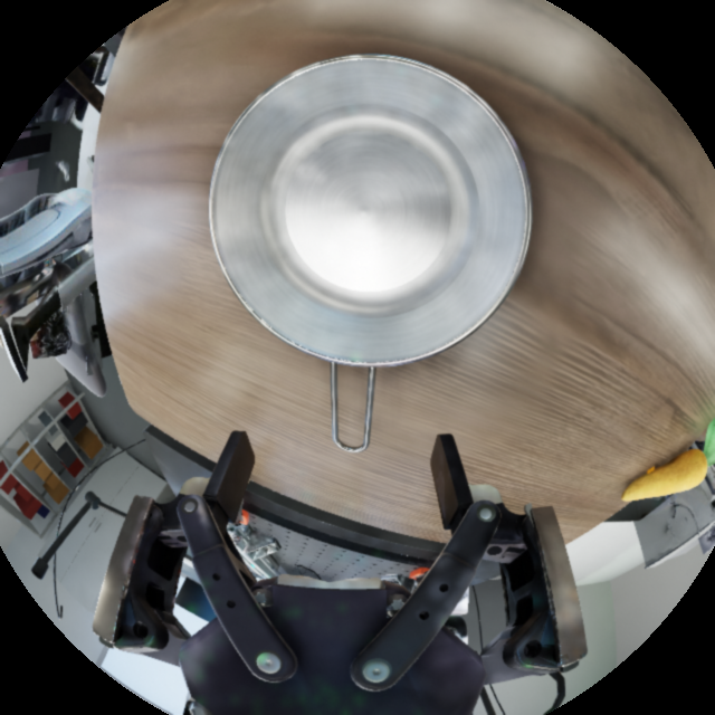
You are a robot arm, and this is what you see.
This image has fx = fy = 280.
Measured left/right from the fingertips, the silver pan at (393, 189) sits 23 mm to the right.
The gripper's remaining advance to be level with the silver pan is 34 mm.
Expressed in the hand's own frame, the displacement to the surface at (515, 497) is 150 mm to the right, 116 mm down and 17 mm forward.
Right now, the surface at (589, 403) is 161 mm from the gripper tips.
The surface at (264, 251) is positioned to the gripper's left.
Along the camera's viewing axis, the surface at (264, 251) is 128 mm out.
